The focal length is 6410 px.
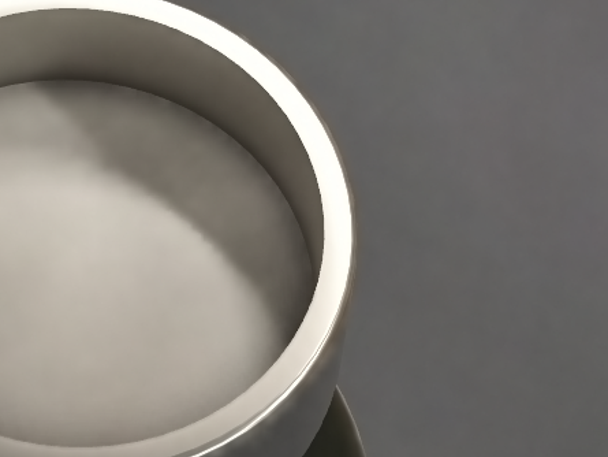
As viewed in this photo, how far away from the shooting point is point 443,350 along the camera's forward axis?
3.122 ft

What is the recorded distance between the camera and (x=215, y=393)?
0.644 m

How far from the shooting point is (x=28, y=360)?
64.4 cm

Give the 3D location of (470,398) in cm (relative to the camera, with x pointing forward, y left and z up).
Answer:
(94.8, -2.5, -2.5)

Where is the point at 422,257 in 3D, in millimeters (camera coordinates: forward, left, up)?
(959, -18, -4)

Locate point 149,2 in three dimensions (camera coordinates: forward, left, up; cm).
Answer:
(64.9, 1.6, 2.3)

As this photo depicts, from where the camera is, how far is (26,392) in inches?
25.30

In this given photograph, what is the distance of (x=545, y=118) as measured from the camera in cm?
97.2

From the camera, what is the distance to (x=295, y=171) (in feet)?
2.126

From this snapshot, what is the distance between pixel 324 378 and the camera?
2.092ft

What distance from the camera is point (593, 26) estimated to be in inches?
38.60

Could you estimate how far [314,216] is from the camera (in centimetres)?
64.5
